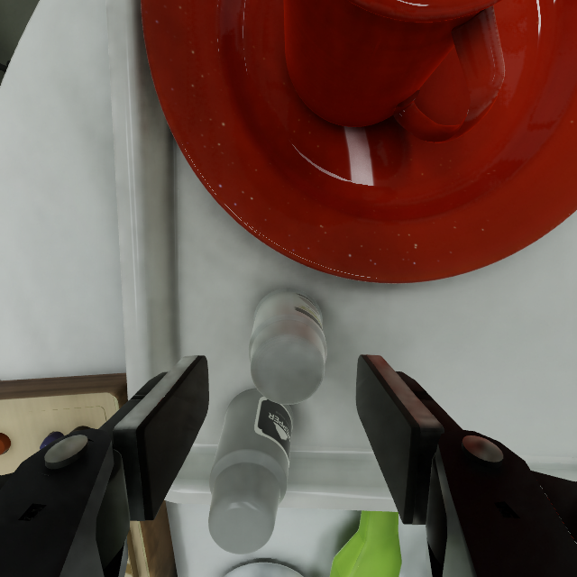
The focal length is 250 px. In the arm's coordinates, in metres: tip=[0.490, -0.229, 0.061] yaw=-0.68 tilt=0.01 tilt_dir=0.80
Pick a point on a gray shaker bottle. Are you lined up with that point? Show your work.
Gray shaker bottle: at (259, 444)
Going straight down, the gripper lands at: (281, 372)
Gap right in the image ≈ -0.013 m
Gap up in the image ≈ -0.051 m
Image right, in the arm's axes = (cos(yaw), sin(yaw)) = (cos(-0.68), sin(-0.68)) = (0.778, -0.629)
Image up, in the arm's axes = (-sin(yaw), cos(yaw)) = (0.629, 0.778)
Move = gap right * image right + gap up * image up = -0.013 * (0.778, -0.629) + (-0.051) * (0.629, 0.778) = (-0.042, -0.032) m
Goal = tip + move = (0.490, -0.229) + (-0.042, -0.032) = (0.448, -0.261) m
Length of the move = sqrt((-0.042)^2 + (-0.032)^2) = 0.053 m
Lined up (within 0.02 m)? 0.053 >= 0.02, so no
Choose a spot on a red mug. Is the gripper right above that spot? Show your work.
Red mug: at (358, 53)
Going straight down, the gripper lands at: (281, 372)
Gap right in the image ≈ 0.027 m
Gap up in the image ≈ 0.116 m
Image right, in the arm's axes = (cos(yaw), sin(yaw)) = (cos(-0.68), sin(-0.68)) = (0.778, -0.629)
Image up, in the arm's axes = (-sin(yaw), cos(yaw)) = (0.629, 0.778)
Move = gap right * image right + gap up * image up = 0.027 * (0.778, -0.629) + 0.116 * (0.629, 0.778) = (0.094, 0.073) m
Goal = tip + move = (0.490, -0.229) + (0.094, 0.073) = (0.584, -0.156) m
Length of the move = sqrt(0.094^2 + 0.073^2) = 0.119 m
Lined up (within 0.02 m)? 0.119 >= 0.02, so no
